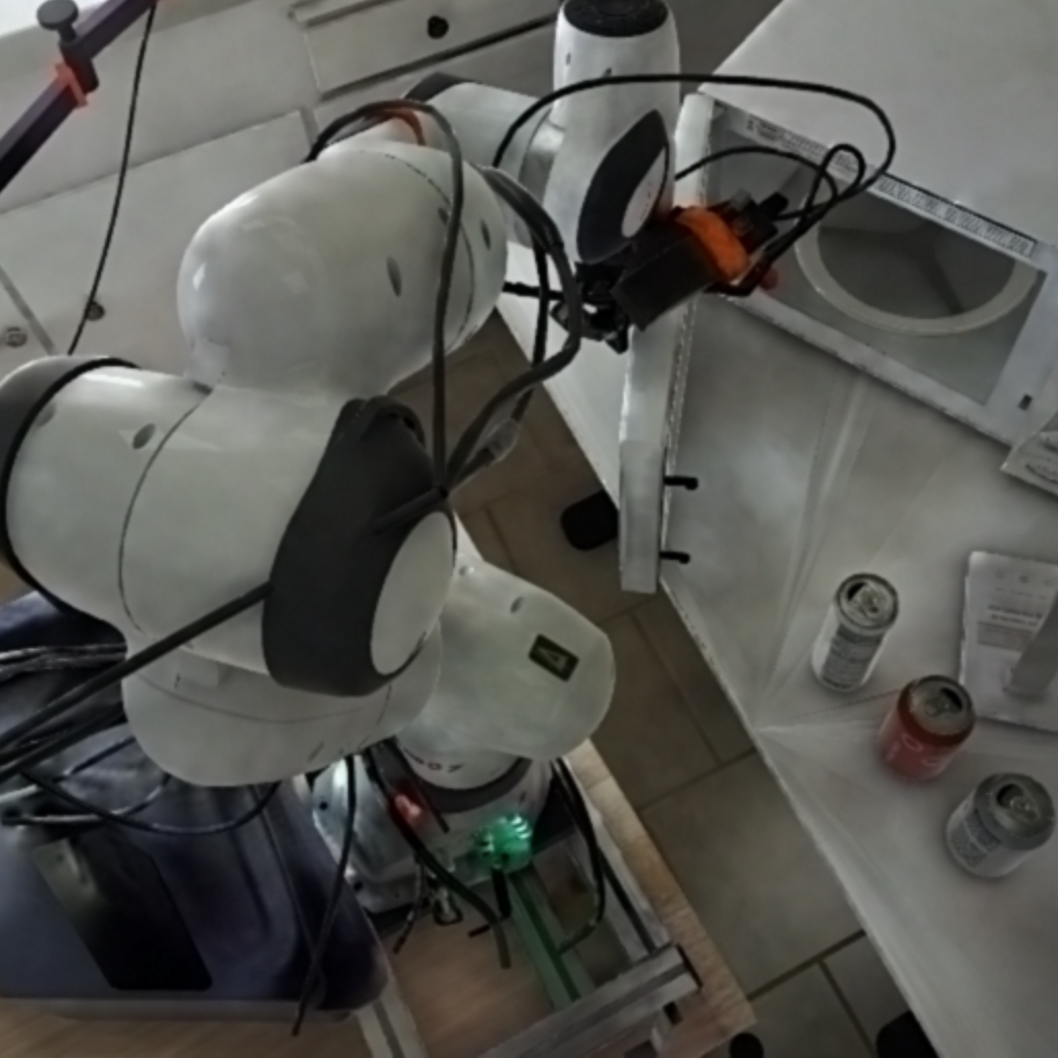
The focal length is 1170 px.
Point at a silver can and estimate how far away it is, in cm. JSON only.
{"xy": [865, 600], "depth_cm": 104.6}
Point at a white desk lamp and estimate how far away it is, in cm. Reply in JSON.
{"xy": [1028, 676], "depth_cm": 109.8}
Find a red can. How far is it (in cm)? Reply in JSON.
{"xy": [921, 754], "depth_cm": 104.7}
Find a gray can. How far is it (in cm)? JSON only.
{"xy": [993, 847], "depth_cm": 98.7}
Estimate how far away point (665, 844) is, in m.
1.829
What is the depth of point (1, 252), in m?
1.763
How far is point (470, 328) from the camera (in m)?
0.572
